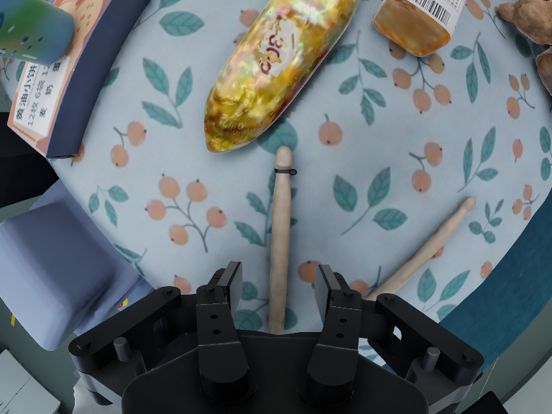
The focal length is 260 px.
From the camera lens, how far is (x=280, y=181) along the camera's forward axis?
0.666 feet

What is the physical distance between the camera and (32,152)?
0.325 m

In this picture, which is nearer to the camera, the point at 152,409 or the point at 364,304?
the point at 152,409

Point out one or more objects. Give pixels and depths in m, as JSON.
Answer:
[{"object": "golden snack packet", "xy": [320, 27], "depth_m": 0.148}, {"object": "wooden stick", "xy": [282, 220], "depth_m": 0.209}]

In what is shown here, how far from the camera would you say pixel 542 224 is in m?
0.222

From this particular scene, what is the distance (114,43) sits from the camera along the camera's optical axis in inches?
6.82

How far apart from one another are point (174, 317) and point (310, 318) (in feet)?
0.606

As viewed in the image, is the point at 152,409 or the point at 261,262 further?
the point at 261,262

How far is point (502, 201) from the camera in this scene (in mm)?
215

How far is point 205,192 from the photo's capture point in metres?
0.220

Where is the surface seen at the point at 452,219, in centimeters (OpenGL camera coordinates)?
(17.3, -1.2, -21.0)

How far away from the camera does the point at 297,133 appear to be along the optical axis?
0.207 meters

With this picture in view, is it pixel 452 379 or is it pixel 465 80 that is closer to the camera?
pixel 452 379

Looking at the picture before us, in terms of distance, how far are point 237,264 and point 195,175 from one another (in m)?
0.107

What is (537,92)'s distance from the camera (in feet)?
0.590

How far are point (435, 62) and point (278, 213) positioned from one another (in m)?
0.211

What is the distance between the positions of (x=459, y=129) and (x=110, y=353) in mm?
300

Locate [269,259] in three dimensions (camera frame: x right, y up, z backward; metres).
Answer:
(-0.006, -0.048, -0.234)
